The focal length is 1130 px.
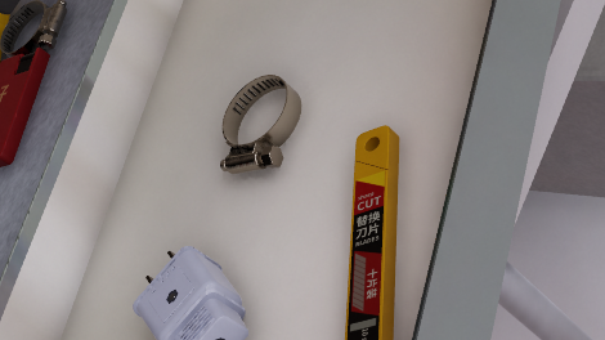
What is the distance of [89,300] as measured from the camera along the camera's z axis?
0.483 m

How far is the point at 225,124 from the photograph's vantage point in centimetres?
47.0

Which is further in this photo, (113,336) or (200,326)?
(113,336)

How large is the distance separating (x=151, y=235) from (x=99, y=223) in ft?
0.119

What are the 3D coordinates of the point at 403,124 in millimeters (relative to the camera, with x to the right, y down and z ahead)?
(38, -17, 418)

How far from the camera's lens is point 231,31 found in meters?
0.518

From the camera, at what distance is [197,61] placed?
0.523 metres

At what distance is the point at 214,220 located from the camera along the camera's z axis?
0.458 metres

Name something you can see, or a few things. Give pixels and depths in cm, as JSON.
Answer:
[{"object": "plug adapter", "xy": [201, 299], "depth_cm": 40.3}, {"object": "red printed box", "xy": [10, 98], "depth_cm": 60.1}, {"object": "metal hose clamp", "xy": [45, 34], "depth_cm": 61.2}]

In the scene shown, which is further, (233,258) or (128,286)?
(128,286)

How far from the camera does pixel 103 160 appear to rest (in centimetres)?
50.9

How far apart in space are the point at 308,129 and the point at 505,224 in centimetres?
11.5

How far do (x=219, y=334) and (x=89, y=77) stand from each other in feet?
0.528

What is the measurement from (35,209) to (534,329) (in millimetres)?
374

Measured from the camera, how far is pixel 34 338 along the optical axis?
18.56 inches

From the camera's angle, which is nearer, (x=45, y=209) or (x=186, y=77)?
(x=45, y=209)

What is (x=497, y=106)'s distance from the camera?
1.191 feet

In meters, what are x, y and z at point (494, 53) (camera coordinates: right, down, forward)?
(0.062, -0.038, 0.364)
